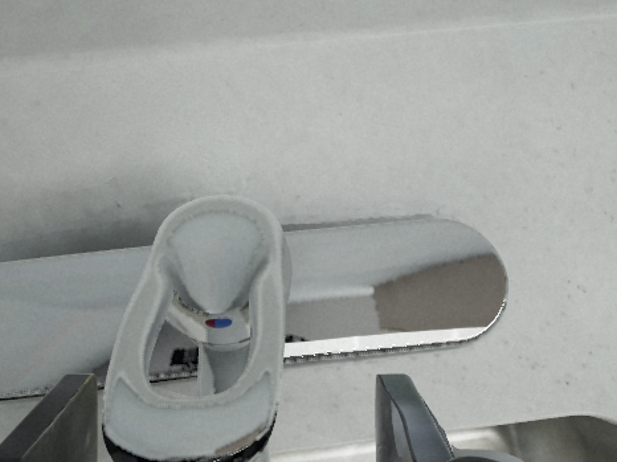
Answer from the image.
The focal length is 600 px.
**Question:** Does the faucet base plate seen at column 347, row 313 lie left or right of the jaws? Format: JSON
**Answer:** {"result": "right"}

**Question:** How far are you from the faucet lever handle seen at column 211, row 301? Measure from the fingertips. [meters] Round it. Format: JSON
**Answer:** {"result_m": 0.04}

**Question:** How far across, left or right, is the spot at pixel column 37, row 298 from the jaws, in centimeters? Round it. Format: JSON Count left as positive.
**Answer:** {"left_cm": 10}

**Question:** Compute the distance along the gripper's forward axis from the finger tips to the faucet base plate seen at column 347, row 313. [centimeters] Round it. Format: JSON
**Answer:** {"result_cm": 13}

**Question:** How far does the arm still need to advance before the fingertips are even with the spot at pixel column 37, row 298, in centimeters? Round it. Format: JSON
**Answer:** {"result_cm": 13}

